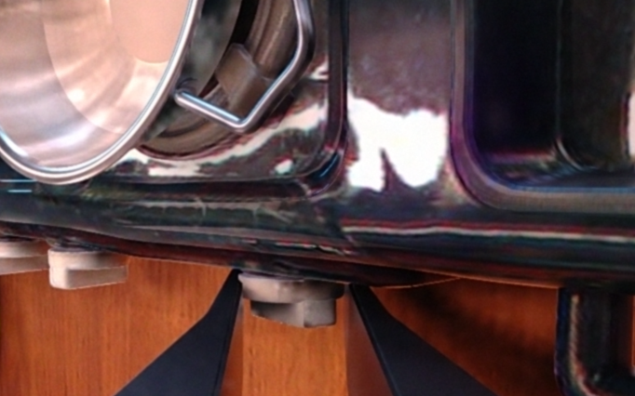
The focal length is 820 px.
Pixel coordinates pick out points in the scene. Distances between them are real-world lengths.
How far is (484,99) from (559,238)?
0.028 metres

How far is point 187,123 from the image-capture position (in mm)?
194

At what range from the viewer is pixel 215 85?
7.40 inches

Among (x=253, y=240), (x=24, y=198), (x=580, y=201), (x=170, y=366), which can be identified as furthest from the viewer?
(x=24, y=198)

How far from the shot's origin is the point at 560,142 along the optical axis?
0.165 metres

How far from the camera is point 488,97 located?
0.483 feet

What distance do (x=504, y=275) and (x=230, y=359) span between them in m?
0.058

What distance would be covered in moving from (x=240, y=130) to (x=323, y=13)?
0.044m

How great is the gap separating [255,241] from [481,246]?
0.189 feet

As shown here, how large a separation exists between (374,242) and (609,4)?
6.3 cm

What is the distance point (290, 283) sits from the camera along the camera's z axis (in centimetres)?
19.1

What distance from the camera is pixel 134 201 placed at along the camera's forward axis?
21.0 centimetres

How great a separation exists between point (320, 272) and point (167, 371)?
0.042m

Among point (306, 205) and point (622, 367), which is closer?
point (622, 367)

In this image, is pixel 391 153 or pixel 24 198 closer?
pixel 391 153

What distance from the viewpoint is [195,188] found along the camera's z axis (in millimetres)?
199

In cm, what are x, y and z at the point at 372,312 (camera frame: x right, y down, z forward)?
(1.2, 2.5, 18.2)

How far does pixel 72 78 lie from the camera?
20.8 cm

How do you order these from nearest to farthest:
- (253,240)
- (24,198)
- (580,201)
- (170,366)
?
(580,201) → (170,366) → (253,240) → (24,198)

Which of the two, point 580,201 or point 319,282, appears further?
point 319,282

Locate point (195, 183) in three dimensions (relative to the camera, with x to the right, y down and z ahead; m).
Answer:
(-0.030, -0.004, 0.200)

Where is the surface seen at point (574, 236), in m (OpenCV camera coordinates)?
(0.041, 0.006, 0.133)

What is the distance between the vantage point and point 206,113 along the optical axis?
14.6 cm
